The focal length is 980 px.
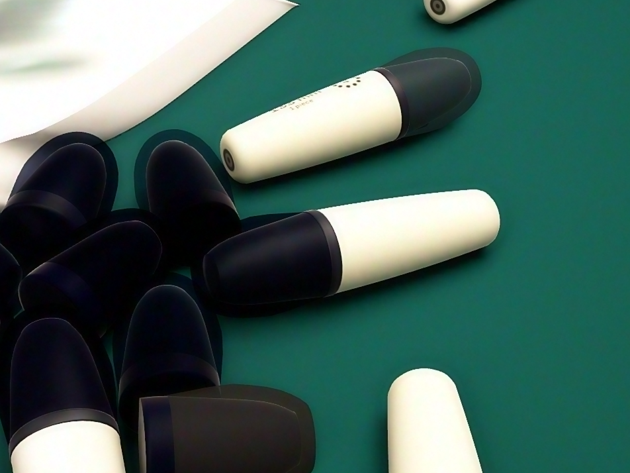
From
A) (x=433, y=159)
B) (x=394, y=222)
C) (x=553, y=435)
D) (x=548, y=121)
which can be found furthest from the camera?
(x=548, y=121)

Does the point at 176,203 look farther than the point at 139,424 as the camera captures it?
Yes

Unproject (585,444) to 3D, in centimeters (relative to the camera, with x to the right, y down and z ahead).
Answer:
(10.6, 8.1, 38.6)

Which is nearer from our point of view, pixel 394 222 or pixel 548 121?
pixel 394 222

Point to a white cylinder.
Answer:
(443, 440)

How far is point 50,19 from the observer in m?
0.521

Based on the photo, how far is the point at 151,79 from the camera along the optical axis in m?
0.490

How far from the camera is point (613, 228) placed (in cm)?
47.7

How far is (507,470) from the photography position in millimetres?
373

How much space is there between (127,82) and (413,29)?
18.7 centimetres

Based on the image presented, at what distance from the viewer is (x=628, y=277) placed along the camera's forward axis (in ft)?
1.489

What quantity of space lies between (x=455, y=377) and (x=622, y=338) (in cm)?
8.1

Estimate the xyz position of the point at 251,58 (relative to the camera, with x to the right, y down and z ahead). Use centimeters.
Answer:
(-3.5, -9.8, 54.1)

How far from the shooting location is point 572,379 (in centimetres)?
40.8

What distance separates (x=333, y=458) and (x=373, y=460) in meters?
0.015

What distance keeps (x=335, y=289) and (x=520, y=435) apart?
0.308 feet

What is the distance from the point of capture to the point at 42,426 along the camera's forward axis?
32.3 cm

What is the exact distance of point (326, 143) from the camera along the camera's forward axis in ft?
1.525
